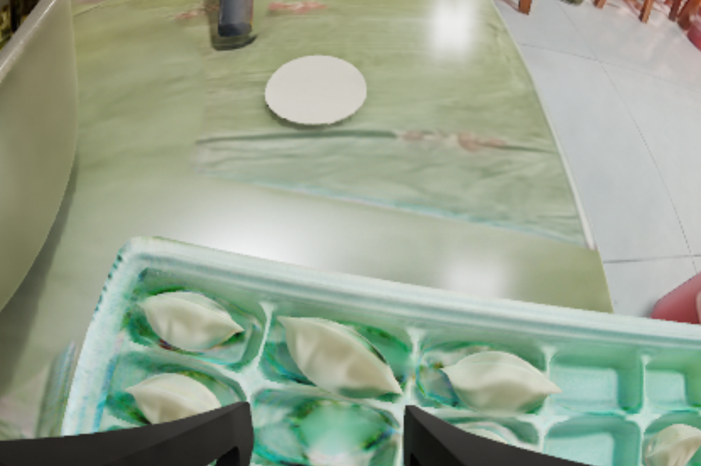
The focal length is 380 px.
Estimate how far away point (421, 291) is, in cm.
14.4
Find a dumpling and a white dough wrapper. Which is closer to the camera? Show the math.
Dumpling: pixel (330, 348), depth ~ 14.1 cm
White dough wrapper: pixel (316, 98), depth ~ 22.7 cm
Comparison: 14.1 < 22.7
Closer to the camera: dumpling
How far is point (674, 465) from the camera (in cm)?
12.1
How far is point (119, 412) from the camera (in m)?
0.129
